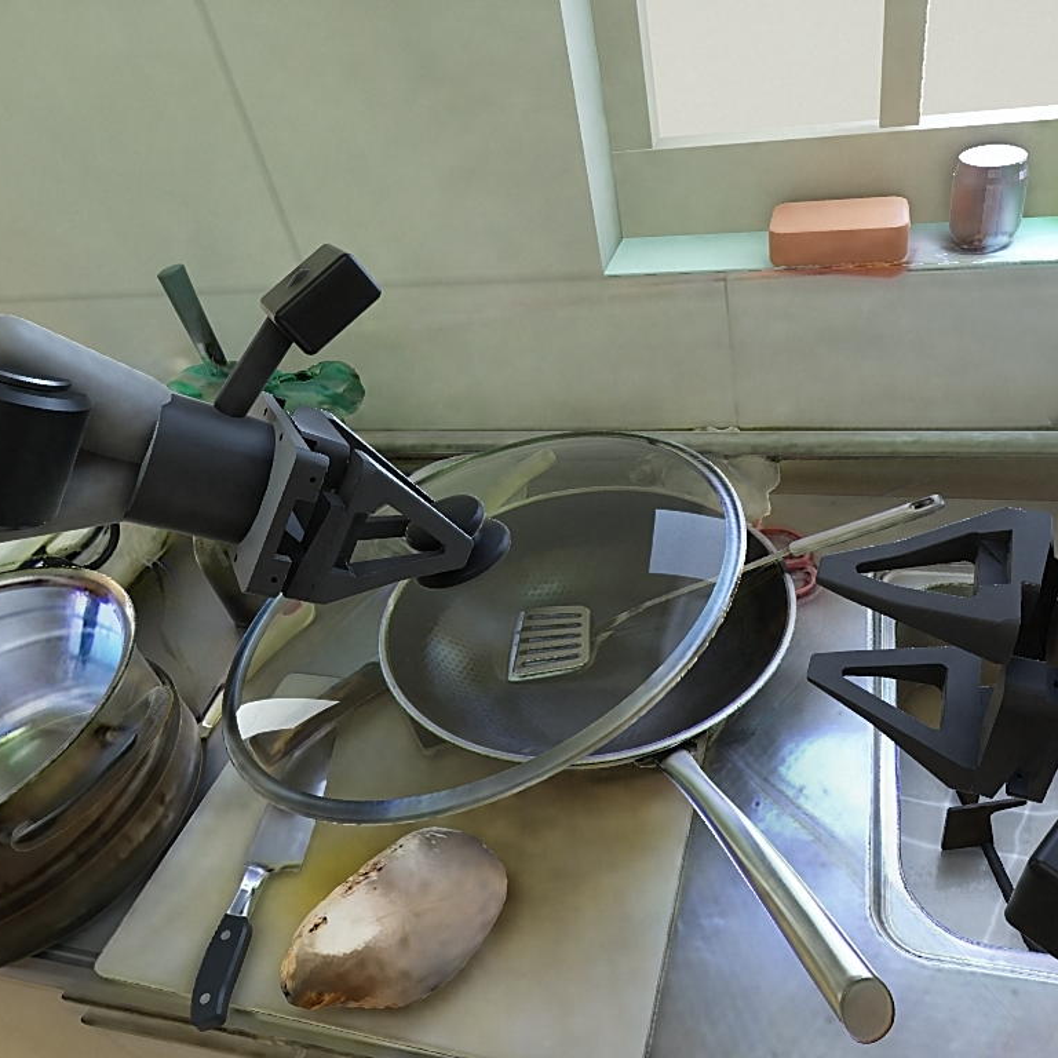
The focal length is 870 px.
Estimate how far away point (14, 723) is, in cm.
81.3
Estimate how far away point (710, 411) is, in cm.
90.4
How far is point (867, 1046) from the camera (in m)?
0.518
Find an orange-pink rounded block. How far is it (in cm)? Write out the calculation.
Position in the image: (857, 225)
Opposite edges: (769, 234), (909, 228)
Size in the image = √((909 - 769)² + (234 - 228)²) = 140 px
True size ≈ 11.7 cm
Depth = focal length · true size / size in the image = 870 · 11.7 / 140 = 72.7 cm
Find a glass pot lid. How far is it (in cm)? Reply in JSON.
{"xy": [362, 723], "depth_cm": 38.7}
